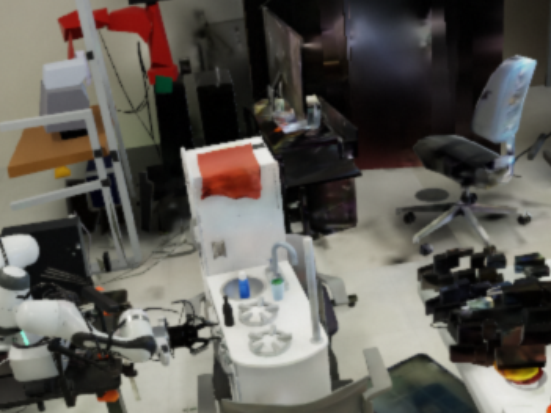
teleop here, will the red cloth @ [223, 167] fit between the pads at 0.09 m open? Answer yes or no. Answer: No
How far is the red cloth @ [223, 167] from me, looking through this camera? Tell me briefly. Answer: Approximately 2.70 m.
